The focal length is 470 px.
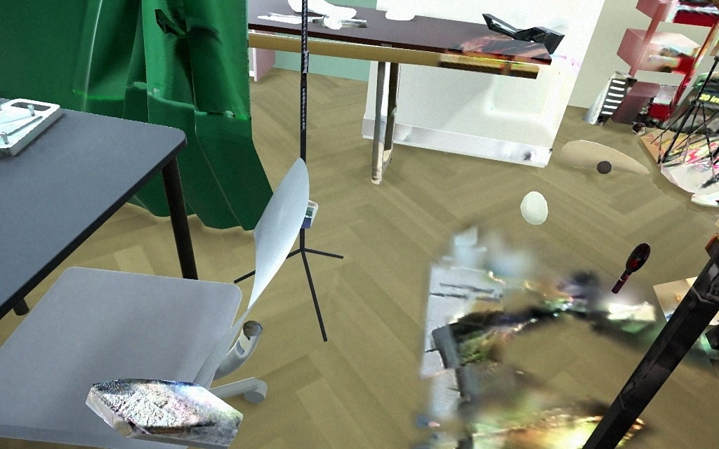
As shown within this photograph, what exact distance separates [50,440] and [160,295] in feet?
1.146

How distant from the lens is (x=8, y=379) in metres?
0.889

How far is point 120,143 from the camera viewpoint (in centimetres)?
102.0

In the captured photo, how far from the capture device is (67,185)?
34.63 inches

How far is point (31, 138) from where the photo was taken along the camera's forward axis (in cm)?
99.6

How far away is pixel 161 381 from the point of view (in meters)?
0.634

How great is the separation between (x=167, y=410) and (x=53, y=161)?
0.613m

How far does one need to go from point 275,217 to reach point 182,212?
32.2cm

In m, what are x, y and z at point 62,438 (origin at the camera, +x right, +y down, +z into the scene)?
(-0.529, 0.381, 0.832)

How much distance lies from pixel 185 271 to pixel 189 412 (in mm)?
688

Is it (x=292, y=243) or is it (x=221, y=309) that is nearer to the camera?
(x=292, y=243)

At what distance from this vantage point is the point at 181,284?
1123 mm

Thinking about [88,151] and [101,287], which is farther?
[101,287]

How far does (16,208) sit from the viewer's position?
32.04 inches

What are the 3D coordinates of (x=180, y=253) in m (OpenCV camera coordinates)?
(-0.468, 0.076, 1.218)

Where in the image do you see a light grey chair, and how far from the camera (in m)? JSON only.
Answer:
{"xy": [89, 367], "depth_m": 0.925}

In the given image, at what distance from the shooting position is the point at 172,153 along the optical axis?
3.338ft

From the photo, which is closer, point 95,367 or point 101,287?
point 95,367
